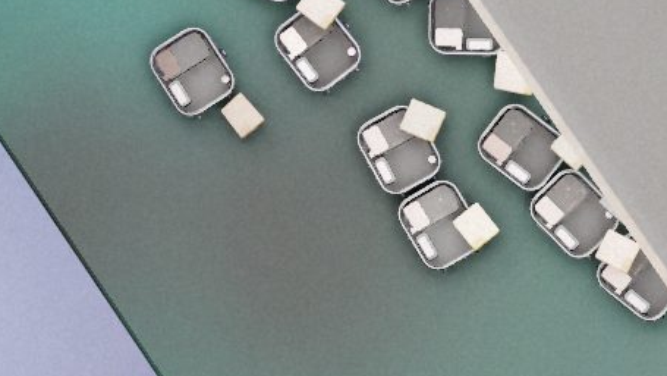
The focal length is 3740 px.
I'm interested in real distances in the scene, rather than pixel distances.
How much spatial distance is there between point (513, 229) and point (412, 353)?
0.289ft

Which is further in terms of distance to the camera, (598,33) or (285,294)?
(285,294)

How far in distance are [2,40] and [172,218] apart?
0.139 metres

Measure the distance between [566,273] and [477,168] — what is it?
77mm

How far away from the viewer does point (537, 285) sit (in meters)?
2.063

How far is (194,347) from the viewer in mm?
2072

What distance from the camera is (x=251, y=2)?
2092mm

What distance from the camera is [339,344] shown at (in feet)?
6.782

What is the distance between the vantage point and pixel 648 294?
6.736ft

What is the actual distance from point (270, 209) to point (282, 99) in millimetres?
62

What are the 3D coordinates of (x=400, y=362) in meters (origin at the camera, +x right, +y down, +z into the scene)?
(0.037, 0.096, 2.064)

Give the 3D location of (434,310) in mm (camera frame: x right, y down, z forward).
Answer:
(56, 68, 2065)

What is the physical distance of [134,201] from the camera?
2.084m

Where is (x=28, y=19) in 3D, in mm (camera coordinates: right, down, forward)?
(-171, -94, 2099)

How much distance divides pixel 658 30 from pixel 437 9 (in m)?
1.212

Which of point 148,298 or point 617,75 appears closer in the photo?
point 617,75

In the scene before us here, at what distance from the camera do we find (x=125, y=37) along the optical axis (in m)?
2.094

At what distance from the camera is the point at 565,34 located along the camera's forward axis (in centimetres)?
86.7

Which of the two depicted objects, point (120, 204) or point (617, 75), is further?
point (120, 204)

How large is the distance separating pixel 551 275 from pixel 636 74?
3.943 feet

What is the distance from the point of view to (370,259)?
6.795 feet
